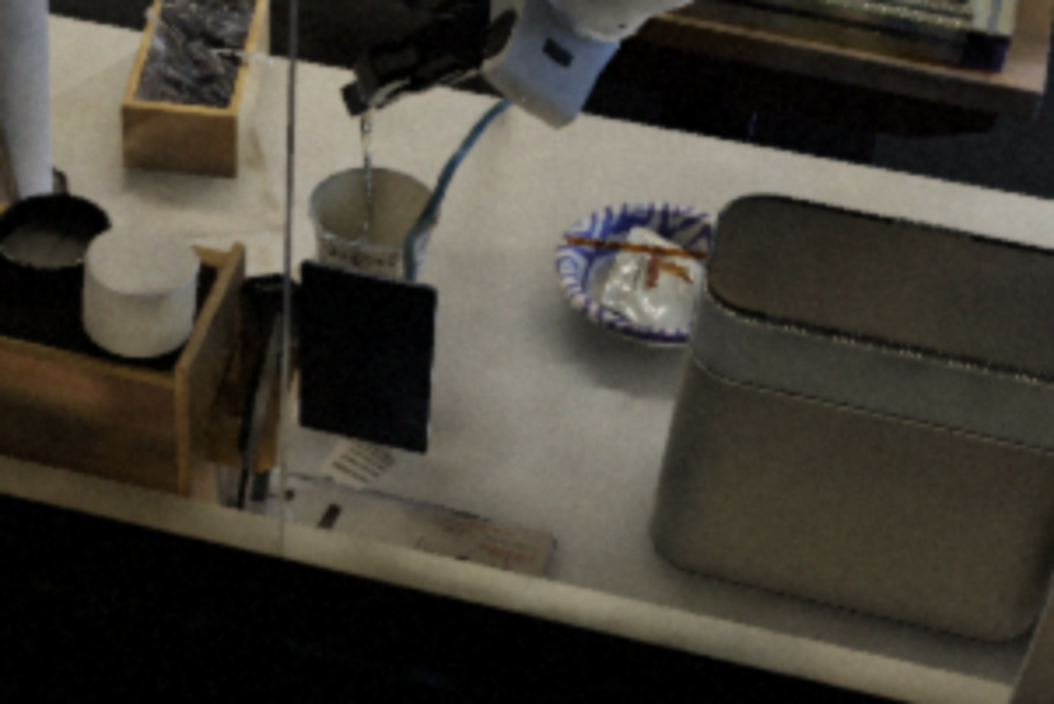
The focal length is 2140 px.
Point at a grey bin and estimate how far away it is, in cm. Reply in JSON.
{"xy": [800, 439], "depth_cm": 124.9}
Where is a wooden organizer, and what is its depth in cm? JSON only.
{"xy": [36, 355], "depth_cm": 120.8}
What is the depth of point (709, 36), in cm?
200.3
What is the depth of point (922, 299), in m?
1.218
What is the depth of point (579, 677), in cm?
120.6
